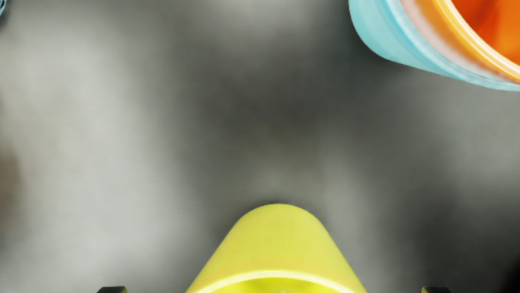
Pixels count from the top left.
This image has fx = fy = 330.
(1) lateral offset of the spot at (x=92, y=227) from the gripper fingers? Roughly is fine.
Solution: 0.10 meters to the left
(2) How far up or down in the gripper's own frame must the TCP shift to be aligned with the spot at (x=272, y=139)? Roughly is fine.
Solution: 0.04 meters up
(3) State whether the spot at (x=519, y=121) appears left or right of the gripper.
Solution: right
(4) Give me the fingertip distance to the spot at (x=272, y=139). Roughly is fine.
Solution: 0.08 meters
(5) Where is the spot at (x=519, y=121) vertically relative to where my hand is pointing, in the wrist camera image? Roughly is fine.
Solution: 0.05 meters up
